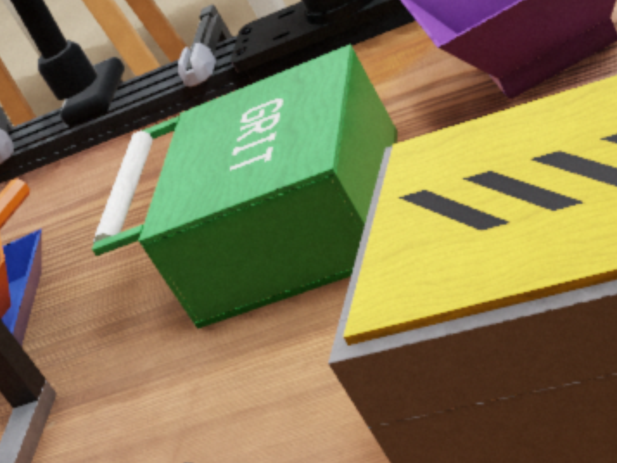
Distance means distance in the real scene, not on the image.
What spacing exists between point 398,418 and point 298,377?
20.5 centimetres

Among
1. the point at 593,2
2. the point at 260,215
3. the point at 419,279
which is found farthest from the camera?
the point at 593,2

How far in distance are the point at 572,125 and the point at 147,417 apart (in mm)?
334

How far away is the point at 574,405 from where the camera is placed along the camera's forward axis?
571mm

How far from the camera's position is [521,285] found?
555mm

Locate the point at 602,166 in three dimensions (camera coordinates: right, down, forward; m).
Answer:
(0.122, -0.027, 0.592)

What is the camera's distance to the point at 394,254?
0.614 m

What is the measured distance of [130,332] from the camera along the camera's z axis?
922 mm

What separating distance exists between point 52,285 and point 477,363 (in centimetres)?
52.5

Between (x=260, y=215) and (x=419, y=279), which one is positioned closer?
(x=419, y=279)

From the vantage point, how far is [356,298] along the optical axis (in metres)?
0.602

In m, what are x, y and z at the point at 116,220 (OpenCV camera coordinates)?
(-0.119, -0.007, 0.878)

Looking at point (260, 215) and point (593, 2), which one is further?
point (593, 2)

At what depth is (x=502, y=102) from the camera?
0.929 meters

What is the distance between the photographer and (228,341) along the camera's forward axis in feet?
2.816

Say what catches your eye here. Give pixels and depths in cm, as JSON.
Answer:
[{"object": "bin", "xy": [275, 154], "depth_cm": 85.1}, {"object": "yellow slotted panel", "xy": [541, 161], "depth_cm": 61.7}]

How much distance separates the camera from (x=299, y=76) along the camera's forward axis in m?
0.922

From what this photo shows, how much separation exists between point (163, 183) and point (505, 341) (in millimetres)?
382
